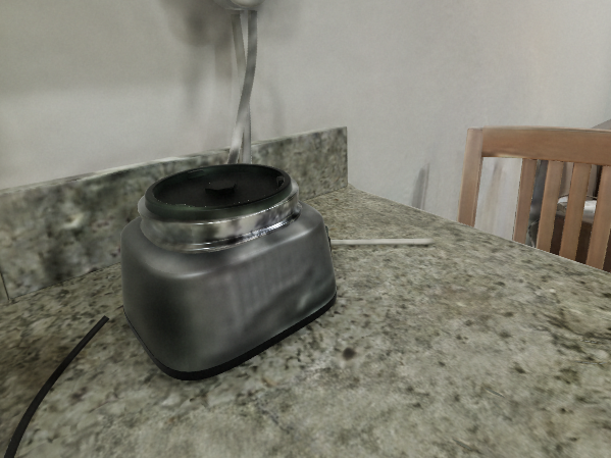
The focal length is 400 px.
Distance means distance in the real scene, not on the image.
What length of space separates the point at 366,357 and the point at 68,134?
0.36 metres

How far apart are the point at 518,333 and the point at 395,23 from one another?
55.5 centimetres

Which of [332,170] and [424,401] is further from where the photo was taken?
[332,170]

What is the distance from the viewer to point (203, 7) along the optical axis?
0.46m

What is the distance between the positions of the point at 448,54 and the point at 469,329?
65.0 cm

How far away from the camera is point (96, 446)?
11.08 inches

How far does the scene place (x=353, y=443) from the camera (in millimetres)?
264

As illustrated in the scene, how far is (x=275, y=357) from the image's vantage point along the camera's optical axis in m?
0.33

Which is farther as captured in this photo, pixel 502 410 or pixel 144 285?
pixel 144 285

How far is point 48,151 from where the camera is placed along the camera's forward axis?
42.1 cm

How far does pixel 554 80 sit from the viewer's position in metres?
1.16

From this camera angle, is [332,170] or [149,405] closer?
[149,405]

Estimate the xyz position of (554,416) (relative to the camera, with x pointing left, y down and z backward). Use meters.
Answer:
(-0.164, 0.119, -0.265)

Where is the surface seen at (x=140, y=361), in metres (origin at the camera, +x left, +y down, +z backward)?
(0.124, 0.097, -0.343)

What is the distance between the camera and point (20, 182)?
41.8 centimetres

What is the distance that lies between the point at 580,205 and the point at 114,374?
31.22 inches

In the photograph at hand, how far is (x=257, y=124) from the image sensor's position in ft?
1.82
